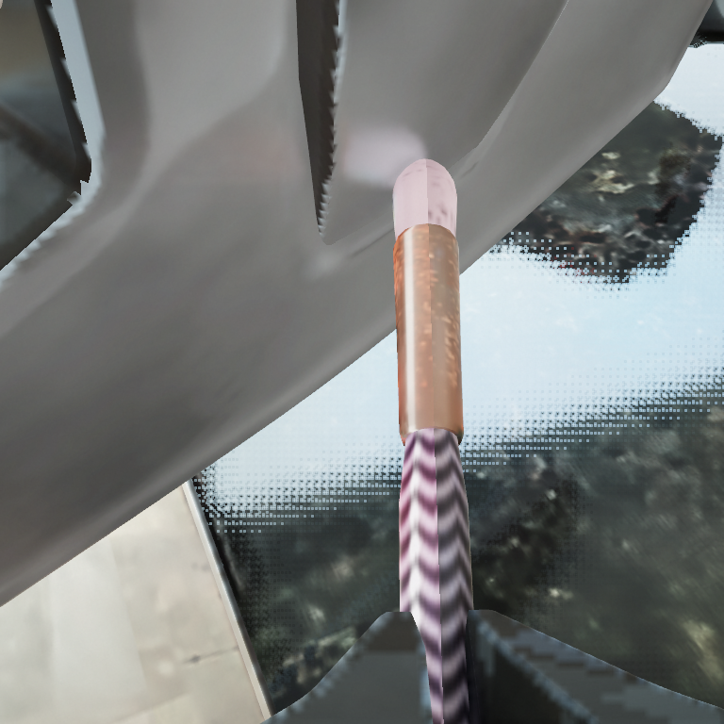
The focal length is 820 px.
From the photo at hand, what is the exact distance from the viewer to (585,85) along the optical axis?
0.163 metres

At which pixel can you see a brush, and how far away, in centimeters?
(436, 480), 9.1 centimeters

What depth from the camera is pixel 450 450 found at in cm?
9.4

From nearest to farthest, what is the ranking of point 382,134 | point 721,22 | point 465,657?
point 465,657
point 382,134
point 721,22

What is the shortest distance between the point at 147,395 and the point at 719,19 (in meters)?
0.315

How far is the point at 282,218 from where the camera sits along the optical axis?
0.359ft

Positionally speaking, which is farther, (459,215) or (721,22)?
(721,22)

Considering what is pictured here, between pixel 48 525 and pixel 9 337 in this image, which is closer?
pixel 9 337

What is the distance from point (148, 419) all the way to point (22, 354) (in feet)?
0.107

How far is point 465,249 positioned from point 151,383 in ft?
0.274

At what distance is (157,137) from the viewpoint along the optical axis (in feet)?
0.272

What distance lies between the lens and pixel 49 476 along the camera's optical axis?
0.363 ft

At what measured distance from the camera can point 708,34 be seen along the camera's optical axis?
344 millimetres

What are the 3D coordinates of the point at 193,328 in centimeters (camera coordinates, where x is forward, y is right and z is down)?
(11.2, -2.3, -0.5)

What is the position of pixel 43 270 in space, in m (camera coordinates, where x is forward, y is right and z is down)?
(0.083, -0.032, -0.009)

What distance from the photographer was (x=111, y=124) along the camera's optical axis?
3.06 inches

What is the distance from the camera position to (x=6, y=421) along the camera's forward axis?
0.313ft

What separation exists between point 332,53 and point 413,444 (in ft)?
0.144
